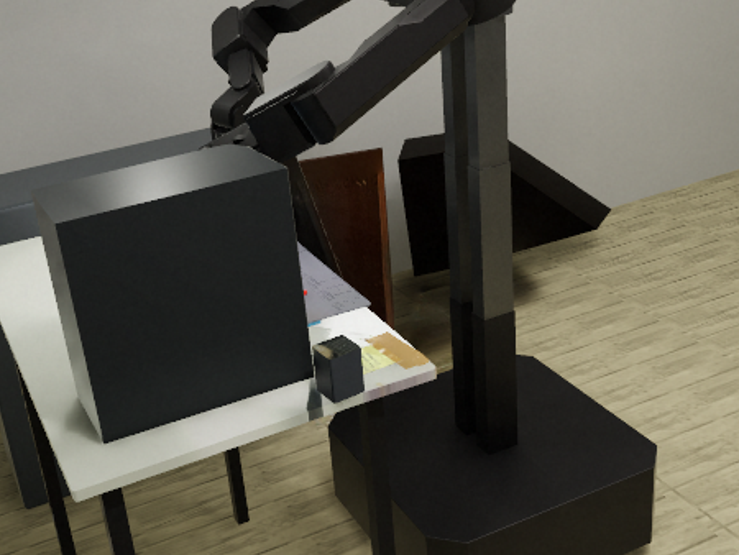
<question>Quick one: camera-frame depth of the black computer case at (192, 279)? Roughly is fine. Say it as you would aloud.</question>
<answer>one hundred fifty-four centimetres</answer>
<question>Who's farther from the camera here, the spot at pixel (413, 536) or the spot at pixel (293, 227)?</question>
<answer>the spot at pixel (413, 536)</answer>
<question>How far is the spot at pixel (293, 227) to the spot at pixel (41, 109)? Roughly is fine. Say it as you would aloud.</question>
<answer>one hundred seventy-eight centimetres</answer>
